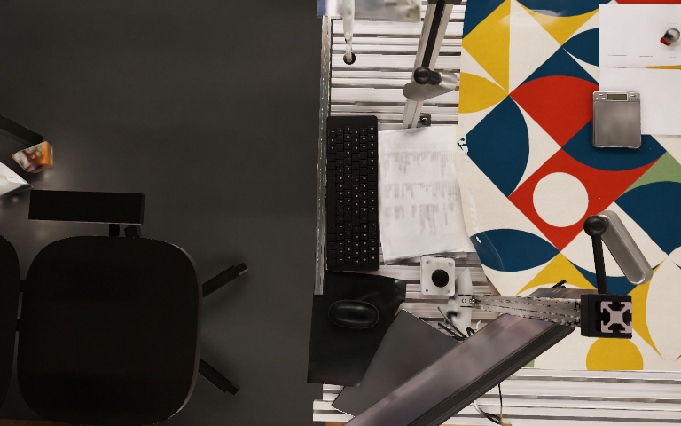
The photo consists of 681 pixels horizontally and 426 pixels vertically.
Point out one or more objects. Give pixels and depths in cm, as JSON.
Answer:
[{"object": "keyboard", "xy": [351, 248], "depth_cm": 156.6}, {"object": "silver pocket scale", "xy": [612, 133], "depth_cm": 158.7}, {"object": "printed sheet", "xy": [430, 181], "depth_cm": 159.3}, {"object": "mouse", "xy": [358, 314], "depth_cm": 152.6}, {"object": "stop switch", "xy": [441, 275], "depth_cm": 148.5}]

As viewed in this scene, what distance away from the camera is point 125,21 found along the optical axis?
2435mm

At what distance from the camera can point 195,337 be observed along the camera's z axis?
183.3 cm

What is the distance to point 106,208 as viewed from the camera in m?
1.659

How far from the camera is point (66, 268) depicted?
6.107 ft

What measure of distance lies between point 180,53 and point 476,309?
55.28 inches

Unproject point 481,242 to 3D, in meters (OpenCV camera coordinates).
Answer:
(0.305, 0.064, 1.561)

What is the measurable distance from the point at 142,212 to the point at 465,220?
0.738m

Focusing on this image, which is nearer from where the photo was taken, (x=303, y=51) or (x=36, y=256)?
(x=36, y=256)

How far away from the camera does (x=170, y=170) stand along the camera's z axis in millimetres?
2370

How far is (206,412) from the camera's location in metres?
2.276

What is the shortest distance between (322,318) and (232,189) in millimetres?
907

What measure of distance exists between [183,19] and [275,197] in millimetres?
685

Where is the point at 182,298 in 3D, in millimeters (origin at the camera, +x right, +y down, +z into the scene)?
(-406, 219, 1845)

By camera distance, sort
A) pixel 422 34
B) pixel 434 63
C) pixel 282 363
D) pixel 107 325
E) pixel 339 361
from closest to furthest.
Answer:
pixel 422 34 → pixel 434 63 → pixel 339 361 → pixel 107 325 → pixel 282 363

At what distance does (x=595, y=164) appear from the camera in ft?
5.243

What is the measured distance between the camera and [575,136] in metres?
1.607

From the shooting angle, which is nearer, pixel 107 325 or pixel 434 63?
pixel 434 63
